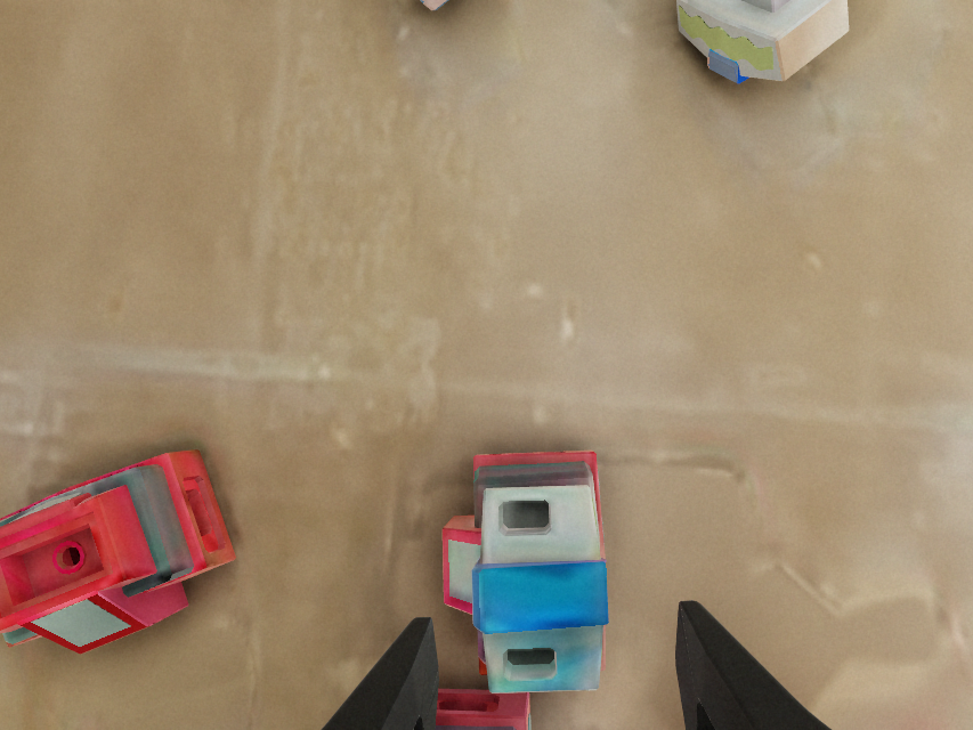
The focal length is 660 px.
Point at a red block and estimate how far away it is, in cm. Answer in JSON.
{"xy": [42, 572], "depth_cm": 14.6}
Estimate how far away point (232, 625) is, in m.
0.165
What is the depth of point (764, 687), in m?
0.080
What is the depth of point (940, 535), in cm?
16.3
